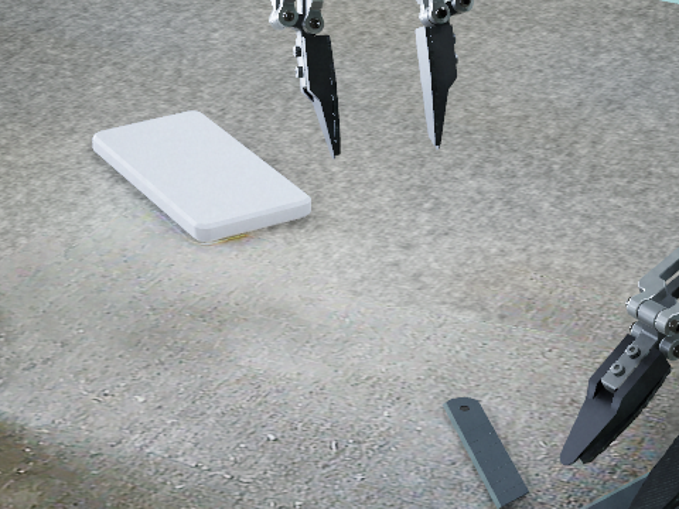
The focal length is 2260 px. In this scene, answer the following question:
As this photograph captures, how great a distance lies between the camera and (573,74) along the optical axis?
57.88 inches

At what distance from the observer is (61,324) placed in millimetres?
1176

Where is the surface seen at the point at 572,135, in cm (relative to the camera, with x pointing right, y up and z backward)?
(14.3, 7.3, -138.4)

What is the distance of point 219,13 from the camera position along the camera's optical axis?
157.2 cm

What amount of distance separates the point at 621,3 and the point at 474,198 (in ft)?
1.100

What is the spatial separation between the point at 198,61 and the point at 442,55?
425mm

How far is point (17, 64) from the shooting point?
149.2 cm

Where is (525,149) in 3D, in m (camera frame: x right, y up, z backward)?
(0.113, 0.064, -1.366)

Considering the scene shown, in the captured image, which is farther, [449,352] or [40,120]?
[40,120]

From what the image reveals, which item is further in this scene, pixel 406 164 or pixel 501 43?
pixel 501 43

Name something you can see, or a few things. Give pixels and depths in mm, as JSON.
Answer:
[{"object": "grey cutter blade", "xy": [481, 443], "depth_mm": 1064}]

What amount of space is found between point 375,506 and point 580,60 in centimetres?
54.8

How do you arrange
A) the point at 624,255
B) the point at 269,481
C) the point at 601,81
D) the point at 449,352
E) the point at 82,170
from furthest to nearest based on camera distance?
the point at 601,81 > the point at 82,170 > the point at 624,255 > the point at 449,352 > the point at 269,481

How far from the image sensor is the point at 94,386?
1.119 meters

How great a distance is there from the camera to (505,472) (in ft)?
3.416

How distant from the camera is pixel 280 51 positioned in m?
1.508

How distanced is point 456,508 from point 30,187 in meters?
0.413

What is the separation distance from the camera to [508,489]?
1.029 m
